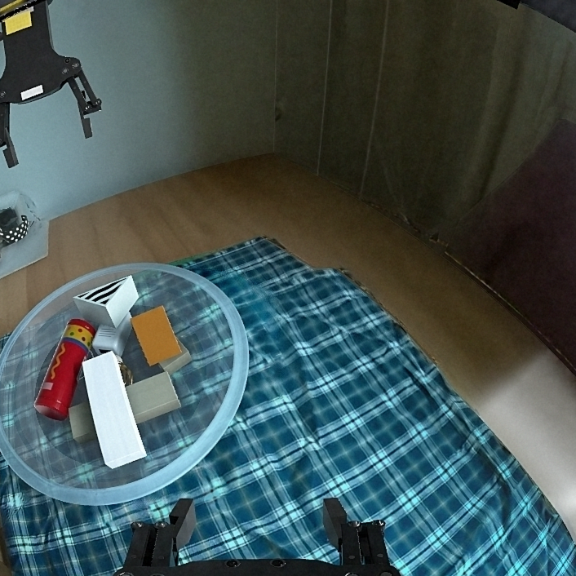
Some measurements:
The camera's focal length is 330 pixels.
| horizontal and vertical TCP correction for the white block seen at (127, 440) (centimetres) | 9 to the left, 2 up |
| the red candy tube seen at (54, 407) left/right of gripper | left |
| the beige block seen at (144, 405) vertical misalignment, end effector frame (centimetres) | 4 up |
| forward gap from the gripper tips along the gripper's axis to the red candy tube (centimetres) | 6 |
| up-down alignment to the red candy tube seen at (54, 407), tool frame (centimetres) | 3 up |
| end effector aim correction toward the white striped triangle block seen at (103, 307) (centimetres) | 13 to the left, 11 up |
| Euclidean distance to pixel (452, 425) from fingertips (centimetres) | 18 |
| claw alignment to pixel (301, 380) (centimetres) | 3 to the right, 6 up |
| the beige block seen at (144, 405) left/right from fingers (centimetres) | 9 to the left |
